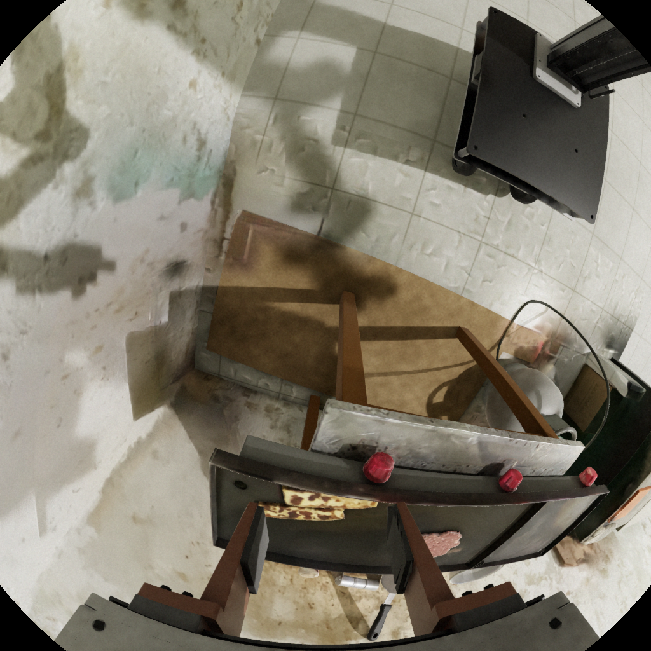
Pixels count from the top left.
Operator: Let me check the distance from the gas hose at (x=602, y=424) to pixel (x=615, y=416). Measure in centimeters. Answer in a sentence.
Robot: The segment joining the gas hose at (x=602, y=424) and pixel (x=615, y=416) has a length of 74.4 centimeters.
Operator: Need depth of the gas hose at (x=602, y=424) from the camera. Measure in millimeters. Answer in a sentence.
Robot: The gas hose at (x=602, y=424) has a depth from the camera of 629 millimeters.
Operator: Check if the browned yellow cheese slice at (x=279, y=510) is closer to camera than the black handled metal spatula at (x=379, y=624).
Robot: Yes
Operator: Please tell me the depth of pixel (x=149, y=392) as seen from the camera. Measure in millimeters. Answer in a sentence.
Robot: The distance from the camera to pixel (x=149, y=392) is 851 millimeters.
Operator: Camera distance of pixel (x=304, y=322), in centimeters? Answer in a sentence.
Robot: In camera coordinates, pixel (x=304, y=322) has a depth of 112.2 centimeters.
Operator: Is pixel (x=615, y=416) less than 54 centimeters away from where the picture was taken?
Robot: No
